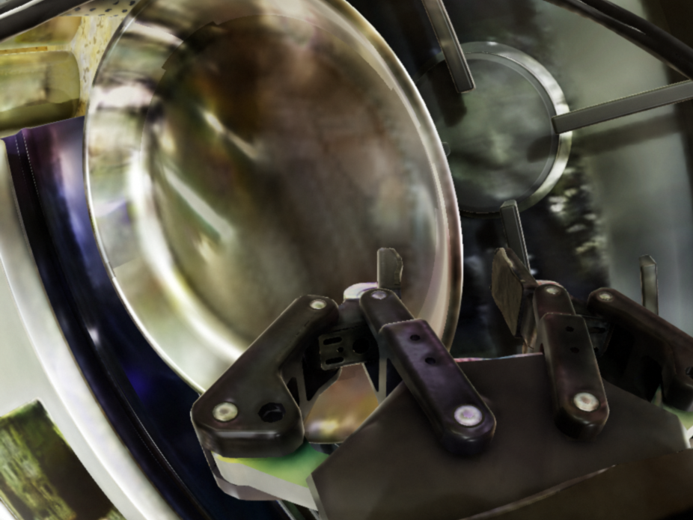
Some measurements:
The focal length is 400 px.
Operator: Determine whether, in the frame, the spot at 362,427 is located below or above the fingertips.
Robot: below
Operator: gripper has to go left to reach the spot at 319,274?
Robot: yes
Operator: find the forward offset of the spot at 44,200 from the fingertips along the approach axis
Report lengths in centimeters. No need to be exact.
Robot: 11 centimeters
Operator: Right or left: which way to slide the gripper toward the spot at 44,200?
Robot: left
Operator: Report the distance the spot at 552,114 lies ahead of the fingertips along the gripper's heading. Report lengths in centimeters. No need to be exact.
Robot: 4 centimeters
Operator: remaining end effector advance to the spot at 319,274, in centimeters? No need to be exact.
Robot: 5 centimeters
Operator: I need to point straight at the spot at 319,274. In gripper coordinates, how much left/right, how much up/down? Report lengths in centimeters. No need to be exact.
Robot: left 6 centimeters and down 3 centimeters
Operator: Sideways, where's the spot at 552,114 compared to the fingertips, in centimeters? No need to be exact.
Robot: right 6 centimeters
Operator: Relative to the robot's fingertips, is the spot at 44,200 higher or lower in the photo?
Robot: higher
